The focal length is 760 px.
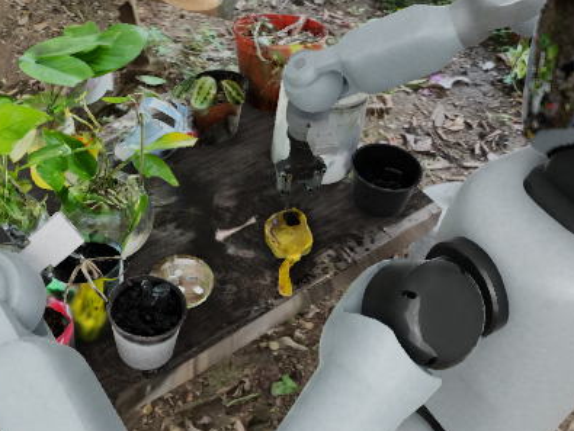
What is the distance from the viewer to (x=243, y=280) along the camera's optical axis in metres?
1.363

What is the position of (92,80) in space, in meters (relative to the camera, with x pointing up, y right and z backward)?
(0.480, -0.692, -2.689)

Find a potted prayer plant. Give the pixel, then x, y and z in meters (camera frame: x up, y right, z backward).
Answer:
(221, 93), at (0.267, -0.143, -1.656)

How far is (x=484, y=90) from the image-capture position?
10.534ft

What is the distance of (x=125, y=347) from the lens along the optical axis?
1.166 meters

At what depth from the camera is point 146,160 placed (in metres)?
1.355

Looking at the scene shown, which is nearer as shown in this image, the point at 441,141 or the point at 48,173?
the point at 48,173

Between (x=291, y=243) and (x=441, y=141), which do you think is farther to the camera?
(x=441, y=141)

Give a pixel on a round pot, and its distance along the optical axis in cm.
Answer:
(134,302), 117.4 cm

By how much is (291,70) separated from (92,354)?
0.553 metres

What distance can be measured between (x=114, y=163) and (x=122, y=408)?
22.23 inches

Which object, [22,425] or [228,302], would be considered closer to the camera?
[22,425]

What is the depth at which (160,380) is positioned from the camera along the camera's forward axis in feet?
3.971

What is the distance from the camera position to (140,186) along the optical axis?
1.293 m

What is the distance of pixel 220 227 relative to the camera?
57.12 inches

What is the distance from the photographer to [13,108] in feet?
3.577

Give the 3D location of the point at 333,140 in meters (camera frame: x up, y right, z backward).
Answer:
(0.123, 0.076, -1.241)

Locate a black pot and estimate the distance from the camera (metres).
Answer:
(390,200), 1.473 metres

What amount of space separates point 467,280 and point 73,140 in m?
0.857

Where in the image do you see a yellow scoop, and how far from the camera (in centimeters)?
(294,238), 144.8 centimeters

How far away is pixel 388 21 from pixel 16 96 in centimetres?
197.8
